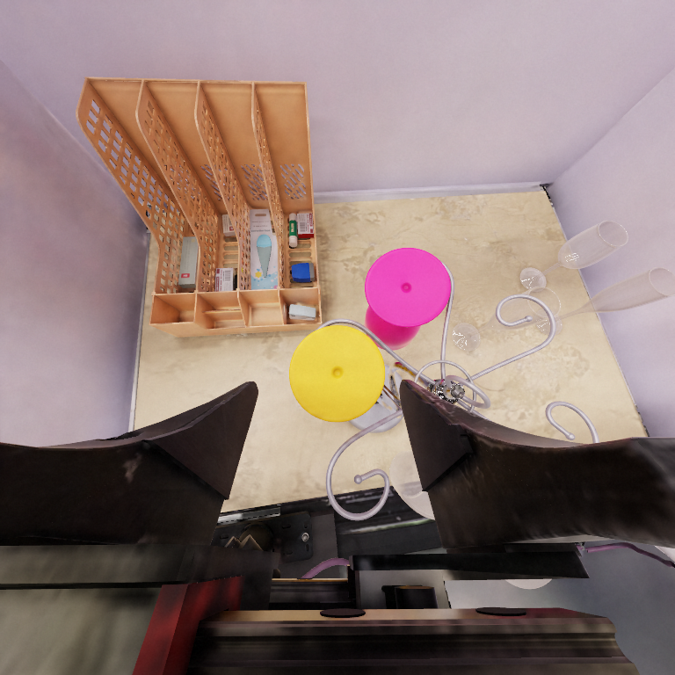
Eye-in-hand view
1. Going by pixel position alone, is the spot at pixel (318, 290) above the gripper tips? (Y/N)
Y.
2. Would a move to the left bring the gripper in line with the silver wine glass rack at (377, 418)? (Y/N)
N.
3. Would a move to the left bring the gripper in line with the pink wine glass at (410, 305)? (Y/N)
N.
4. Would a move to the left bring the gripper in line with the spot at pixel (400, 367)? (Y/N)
N.
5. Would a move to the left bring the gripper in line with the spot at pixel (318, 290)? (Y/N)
Y.
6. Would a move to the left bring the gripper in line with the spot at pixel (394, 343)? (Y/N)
N.
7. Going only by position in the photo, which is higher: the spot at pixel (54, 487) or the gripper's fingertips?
The gripper's fingertips.
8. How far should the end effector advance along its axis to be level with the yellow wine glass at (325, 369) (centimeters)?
2.9 cm.
